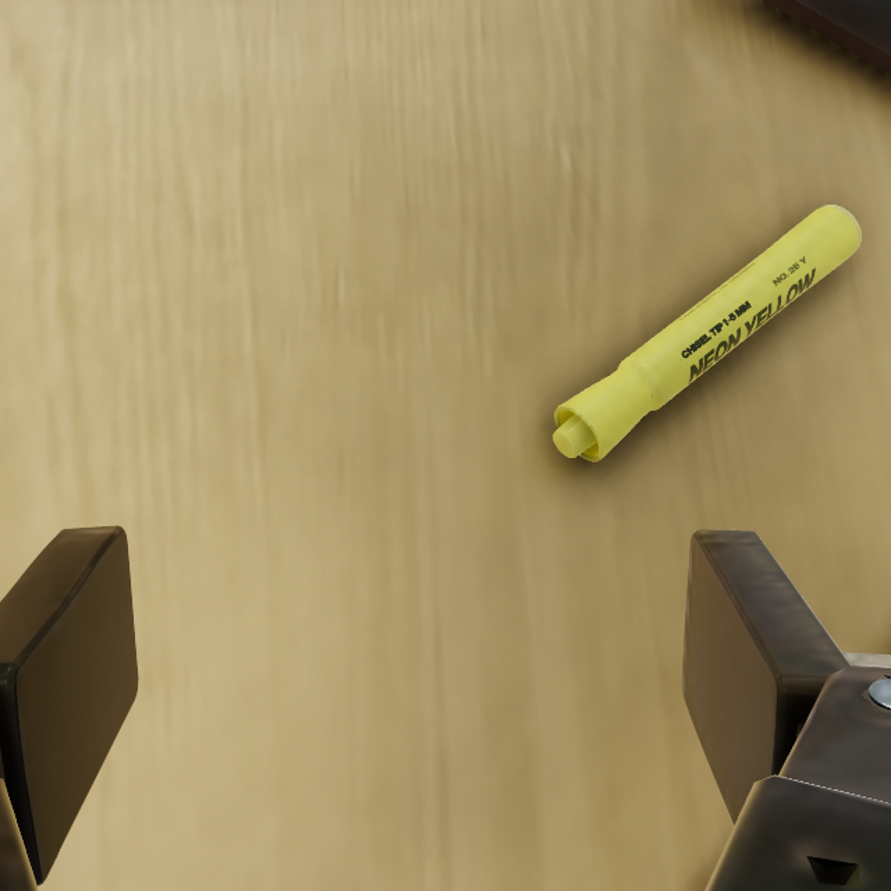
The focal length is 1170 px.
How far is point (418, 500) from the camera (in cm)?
31.8
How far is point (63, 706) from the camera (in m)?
0.112
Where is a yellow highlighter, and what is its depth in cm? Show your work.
Location: (791, 259)
Opposite edges: (726, 280), (762, 325)
Size in pixels = √((762 − 726)² + (325 − 280)²) = 58 px
Physical size ≈ 1.7 cm
Depth = focal length × physical size / size in pixels = 1170 × 1.7 / 58 = 34.3 cm
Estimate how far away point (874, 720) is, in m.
0.088
